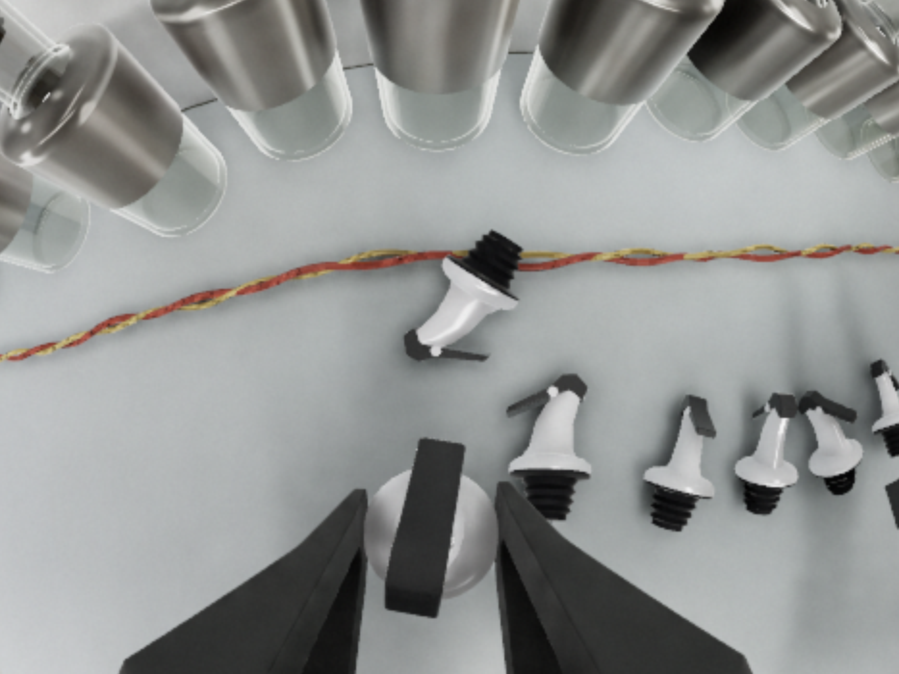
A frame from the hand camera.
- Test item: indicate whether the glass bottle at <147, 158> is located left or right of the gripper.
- Left.
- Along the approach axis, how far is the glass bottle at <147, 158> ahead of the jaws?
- 65 millimeters.
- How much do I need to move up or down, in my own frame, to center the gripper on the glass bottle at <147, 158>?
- Up by 92 millimeters.
